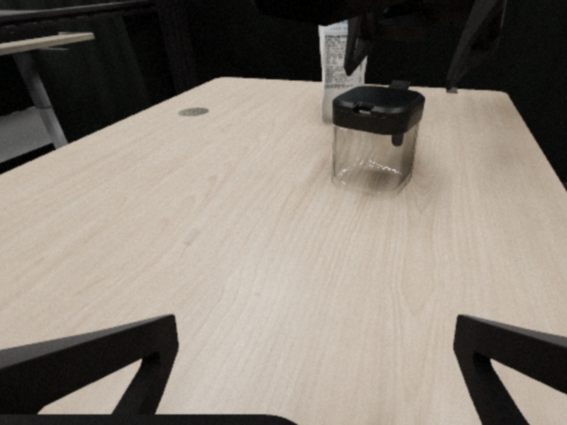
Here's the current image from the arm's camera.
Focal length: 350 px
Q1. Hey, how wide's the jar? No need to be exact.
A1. 8 cm

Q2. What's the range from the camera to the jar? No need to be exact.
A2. 30 cm

